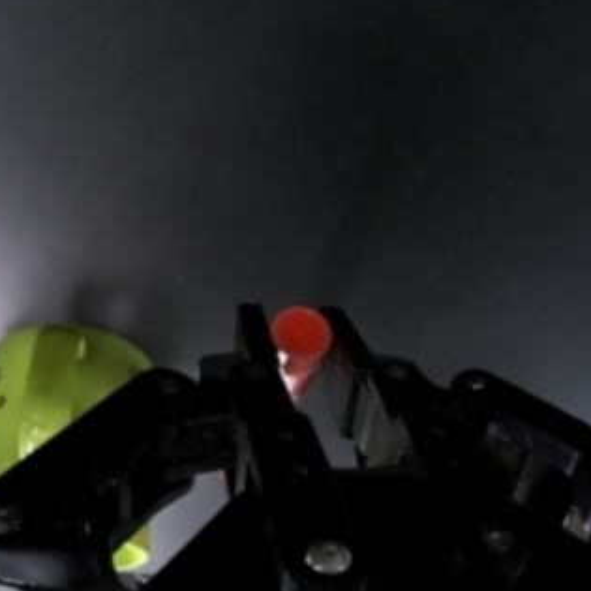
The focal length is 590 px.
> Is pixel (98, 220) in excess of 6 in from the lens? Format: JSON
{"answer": true}
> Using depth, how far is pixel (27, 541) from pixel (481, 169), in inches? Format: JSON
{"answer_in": 7.3}
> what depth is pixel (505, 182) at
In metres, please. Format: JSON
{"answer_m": 0.208}
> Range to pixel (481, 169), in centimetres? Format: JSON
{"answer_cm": 20.2}
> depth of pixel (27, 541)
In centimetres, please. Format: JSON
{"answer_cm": 7.1}
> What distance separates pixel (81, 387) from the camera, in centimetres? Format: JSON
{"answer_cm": 23.2}
